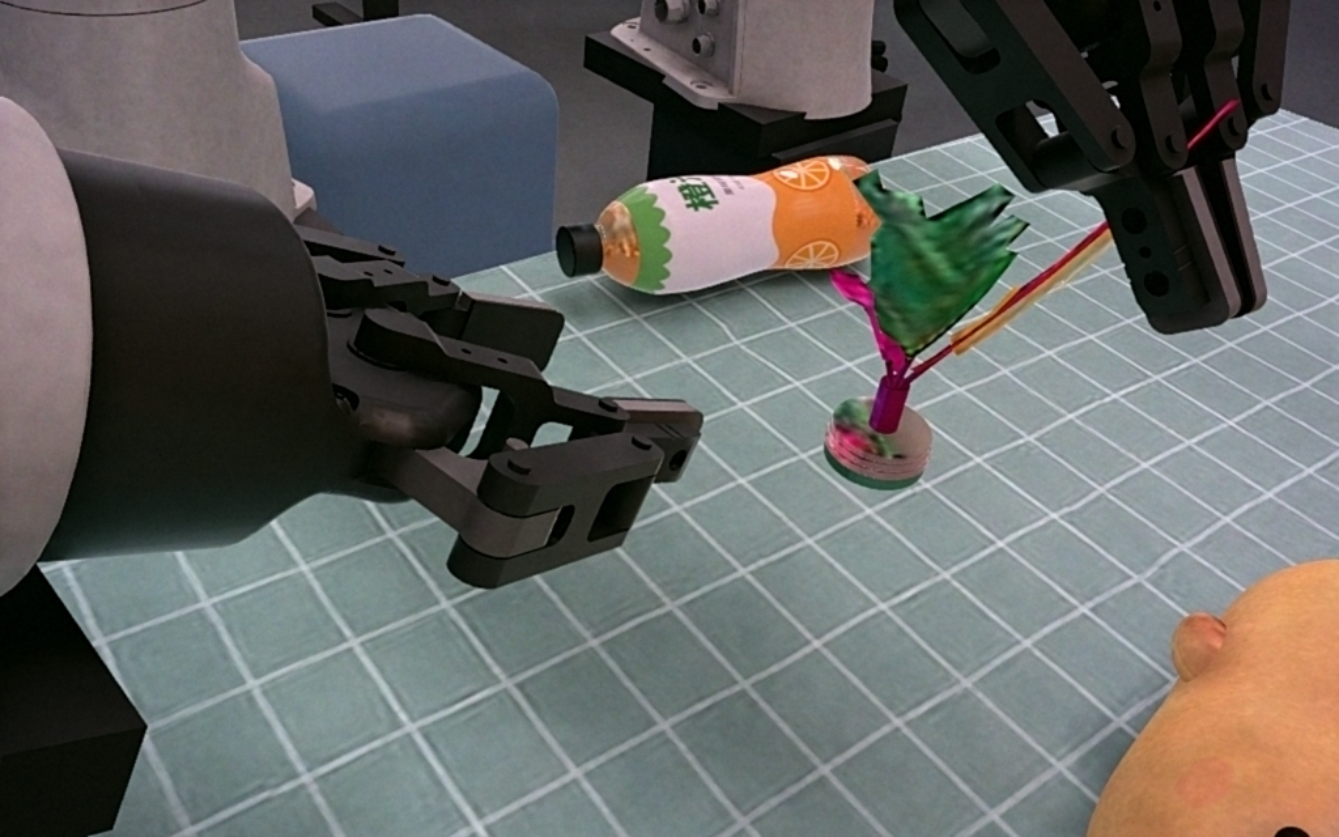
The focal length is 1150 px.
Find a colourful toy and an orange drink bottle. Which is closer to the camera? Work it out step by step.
Colourful toy: pixel (905, 285), depth ≈ 32.0 cm
Orange drink bottle: pixel (691, 213), depth ≈ 63.1 cm
Depths: 32.0 < 63.1
Closer to the camera: colourful toy
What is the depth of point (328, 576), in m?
0.47
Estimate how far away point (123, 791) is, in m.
0.22
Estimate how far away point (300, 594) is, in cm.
45.7
